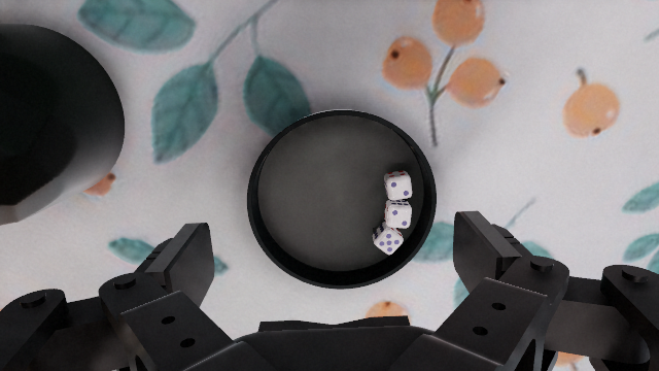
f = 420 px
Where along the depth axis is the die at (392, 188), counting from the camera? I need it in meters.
0.185 meters
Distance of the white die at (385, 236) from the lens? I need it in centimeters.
19.2 centimeters
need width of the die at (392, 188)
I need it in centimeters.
1.1 centimeters
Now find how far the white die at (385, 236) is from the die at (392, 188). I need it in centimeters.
2.3 centimeters
